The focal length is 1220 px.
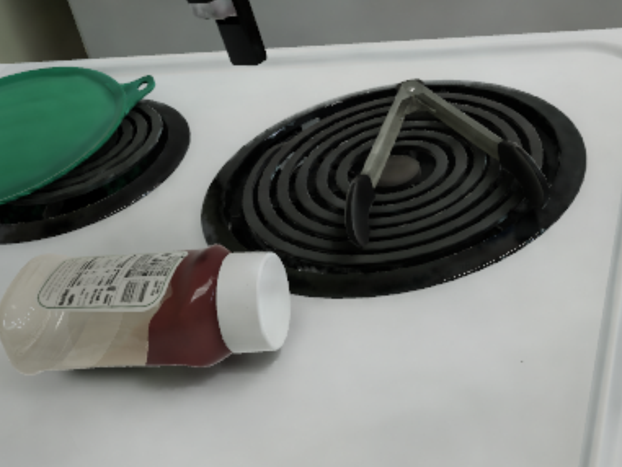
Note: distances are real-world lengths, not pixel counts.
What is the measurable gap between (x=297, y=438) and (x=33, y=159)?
0.359 metres

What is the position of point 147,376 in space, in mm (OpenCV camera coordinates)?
(-88, 77, 669)

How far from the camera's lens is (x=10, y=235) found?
81.2 centimetres

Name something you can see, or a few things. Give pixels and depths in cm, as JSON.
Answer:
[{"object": "green disc", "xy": [23, 139], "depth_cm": 89.4}, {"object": "tomato ketchup bottle", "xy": [85, 322], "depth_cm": 64.2}]

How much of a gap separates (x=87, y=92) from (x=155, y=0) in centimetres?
32.2

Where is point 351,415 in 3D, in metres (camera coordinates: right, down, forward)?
(0.020, 0.090, 0.604)

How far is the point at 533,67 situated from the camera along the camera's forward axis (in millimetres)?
855

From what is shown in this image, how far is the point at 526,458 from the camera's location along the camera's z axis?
1.813 ft

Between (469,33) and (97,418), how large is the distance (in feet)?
2.088

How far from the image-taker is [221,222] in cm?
76.4

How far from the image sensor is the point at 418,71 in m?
0.888

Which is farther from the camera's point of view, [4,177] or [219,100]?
[219,100]

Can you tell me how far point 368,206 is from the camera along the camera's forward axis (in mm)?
721

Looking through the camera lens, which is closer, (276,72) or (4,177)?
(4,177)

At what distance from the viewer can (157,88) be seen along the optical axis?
3.138 feet

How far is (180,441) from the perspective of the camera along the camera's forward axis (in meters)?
0.620

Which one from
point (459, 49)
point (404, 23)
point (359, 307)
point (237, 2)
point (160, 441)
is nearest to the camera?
point (237, 2)

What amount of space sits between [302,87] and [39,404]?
34.1cm
